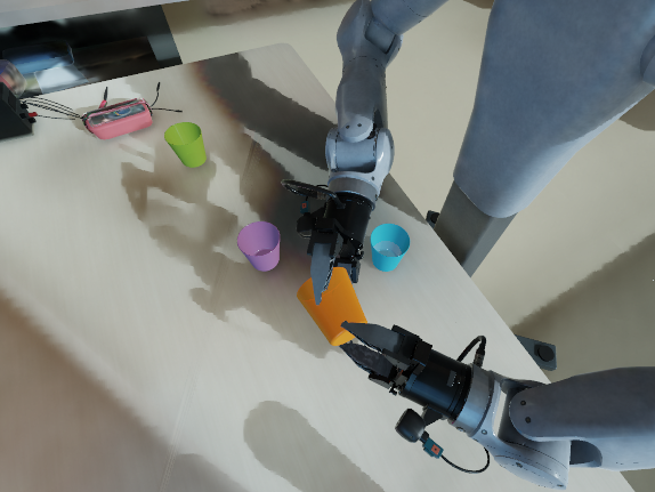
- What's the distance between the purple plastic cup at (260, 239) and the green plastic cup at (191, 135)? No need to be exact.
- 0.34 m
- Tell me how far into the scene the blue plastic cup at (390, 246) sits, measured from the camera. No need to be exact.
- 0.72 m
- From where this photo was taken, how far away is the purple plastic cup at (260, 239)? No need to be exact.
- 0.73 m
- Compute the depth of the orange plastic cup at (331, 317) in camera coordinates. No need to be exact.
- 0.45 m
